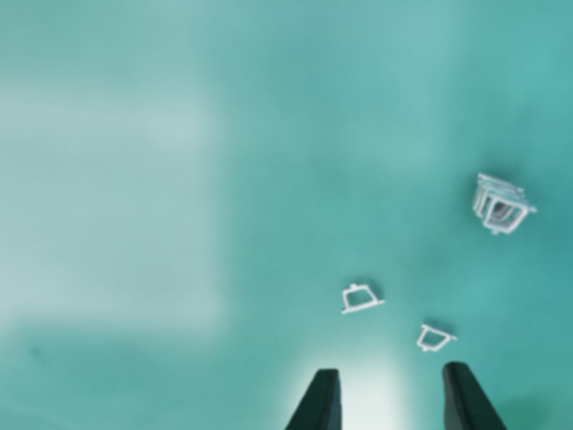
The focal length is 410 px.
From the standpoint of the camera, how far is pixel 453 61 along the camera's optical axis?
0.076m

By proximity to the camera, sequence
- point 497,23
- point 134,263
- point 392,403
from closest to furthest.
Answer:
1. point 497,23
2. point 134,263
3. point 392,403

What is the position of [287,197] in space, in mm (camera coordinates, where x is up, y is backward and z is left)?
(4, -101, -1)

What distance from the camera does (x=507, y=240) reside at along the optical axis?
97 millimetres

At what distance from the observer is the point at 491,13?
7.0 centimetres

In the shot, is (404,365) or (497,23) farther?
(404,365)

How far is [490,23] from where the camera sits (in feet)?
0.234

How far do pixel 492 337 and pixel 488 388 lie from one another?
2.5 cm

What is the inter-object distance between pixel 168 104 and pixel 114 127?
0.044 feet

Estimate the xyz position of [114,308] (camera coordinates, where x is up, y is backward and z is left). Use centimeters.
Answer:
(-2.5, -12.8, 4.4)

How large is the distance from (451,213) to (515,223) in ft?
0.054

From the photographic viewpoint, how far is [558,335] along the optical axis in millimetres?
113

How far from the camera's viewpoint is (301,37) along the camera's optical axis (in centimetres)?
8.0

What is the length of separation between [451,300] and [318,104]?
6.8 centimetres

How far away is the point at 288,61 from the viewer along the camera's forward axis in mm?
83

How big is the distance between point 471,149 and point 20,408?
16.2 centimetres

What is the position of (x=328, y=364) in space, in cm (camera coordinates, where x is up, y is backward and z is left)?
(-4.6, -13.1, -1.5)

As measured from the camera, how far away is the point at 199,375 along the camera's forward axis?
141 mm

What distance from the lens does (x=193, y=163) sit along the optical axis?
9.9 centimetres

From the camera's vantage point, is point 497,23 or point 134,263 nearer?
point 497,23

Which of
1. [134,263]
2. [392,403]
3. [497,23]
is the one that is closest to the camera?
[497,23]
